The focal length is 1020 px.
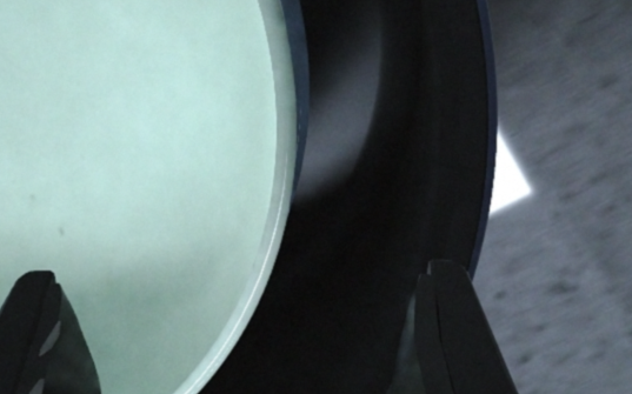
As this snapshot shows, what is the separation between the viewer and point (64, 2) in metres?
0.20

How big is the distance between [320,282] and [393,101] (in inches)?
1.71

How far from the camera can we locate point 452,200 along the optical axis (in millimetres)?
139

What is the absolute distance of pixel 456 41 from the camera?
132mm

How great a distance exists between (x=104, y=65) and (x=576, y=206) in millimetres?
107

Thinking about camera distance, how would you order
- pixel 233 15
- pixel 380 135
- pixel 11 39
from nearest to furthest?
pixel 233 15, pixel 11 39, pixel 380 135

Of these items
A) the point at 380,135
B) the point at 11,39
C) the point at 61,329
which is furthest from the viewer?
the point at 380,135

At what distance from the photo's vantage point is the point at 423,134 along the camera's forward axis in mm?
182

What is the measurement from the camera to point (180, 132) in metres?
0.19

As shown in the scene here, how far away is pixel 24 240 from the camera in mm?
206

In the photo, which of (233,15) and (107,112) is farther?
(107,112)

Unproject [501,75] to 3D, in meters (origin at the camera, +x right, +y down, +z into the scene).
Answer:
(0.040, -0.026, 0.219)

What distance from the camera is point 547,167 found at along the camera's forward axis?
224mm

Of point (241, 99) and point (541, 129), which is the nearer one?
point (241, 99)

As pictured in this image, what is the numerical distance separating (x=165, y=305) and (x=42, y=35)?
5.8 cm

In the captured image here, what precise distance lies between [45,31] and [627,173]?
0.13m

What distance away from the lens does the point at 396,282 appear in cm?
16.3

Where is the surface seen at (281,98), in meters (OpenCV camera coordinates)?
(-0.005, -0.014, 0.141)

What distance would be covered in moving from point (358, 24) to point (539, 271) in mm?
70

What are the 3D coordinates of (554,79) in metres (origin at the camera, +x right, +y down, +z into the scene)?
(0.051, -0.025, 0.218)

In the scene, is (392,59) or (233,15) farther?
(392,59)

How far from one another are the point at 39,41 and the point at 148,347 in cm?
6.4

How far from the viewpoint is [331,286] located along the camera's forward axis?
8.62 inches
